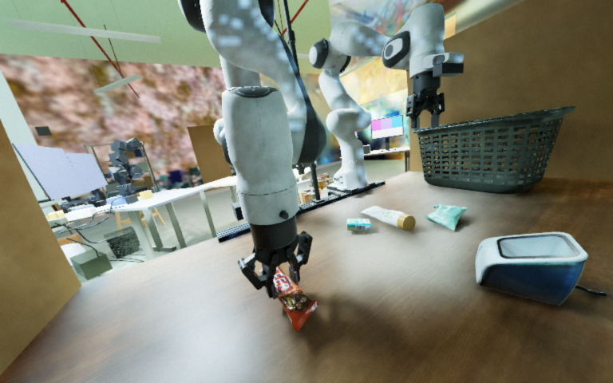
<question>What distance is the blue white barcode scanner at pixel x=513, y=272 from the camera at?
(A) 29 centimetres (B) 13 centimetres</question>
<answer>A</answer>
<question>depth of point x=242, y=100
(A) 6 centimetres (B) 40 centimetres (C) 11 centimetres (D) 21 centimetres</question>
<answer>D</answer>
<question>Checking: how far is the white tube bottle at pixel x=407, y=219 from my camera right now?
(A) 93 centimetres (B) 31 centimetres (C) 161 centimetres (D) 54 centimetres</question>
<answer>D</answer>
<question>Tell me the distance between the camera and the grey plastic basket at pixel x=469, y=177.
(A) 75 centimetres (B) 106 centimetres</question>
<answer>A</answer>
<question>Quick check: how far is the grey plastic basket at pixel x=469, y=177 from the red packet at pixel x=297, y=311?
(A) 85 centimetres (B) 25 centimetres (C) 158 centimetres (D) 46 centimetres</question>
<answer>A</answer>
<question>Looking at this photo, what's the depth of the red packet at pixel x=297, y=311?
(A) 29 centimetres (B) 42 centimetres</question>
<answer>A</answer>
